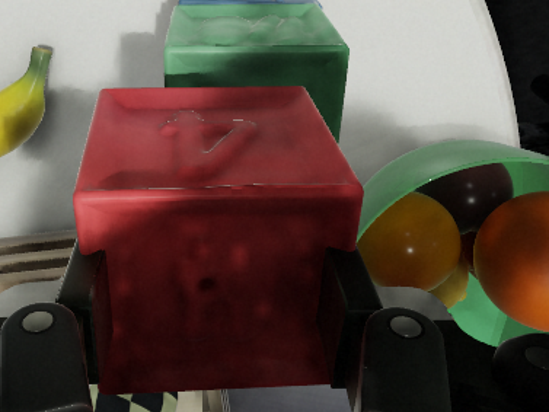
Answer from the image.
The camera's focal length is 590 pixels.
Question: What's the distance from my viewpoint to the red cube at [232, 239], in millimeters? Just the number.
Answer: 115

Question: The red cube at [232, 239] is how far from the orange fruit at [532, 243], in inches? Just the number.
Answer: 8.8

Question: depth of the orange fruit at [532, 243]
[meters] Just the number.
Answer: 0.299

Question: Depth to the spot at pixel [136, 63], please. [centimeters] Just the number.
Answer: 32.7

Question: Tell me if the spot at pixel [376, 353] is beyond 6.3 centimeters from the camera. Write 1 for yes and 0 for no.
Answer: 1

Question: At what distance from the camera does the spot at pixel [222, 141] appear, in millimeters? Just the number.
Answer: 126

